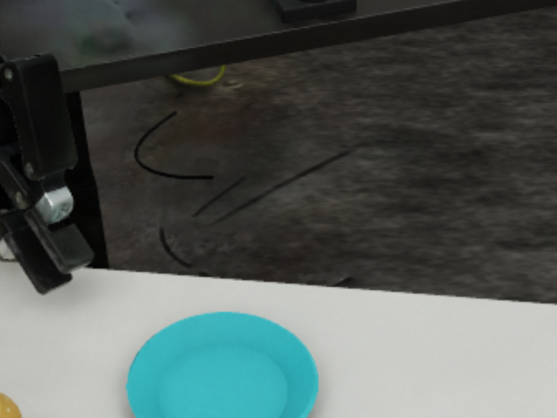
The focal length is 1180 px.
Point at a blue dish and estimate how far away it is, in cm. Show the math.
Location: (219, 357)
Edges: (125, 383), (317, 383)
Span in the image = 317 − 125 = 192 px
Actual span ≈ 9.5 cm
Distance = focal length × actual span / span in the image = 1180 × 9.5 / 192 = 58.4 cm
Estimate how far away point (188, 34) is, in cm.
84.1
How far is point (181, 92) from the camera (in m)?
2.241
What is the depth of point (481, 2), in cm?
85.8
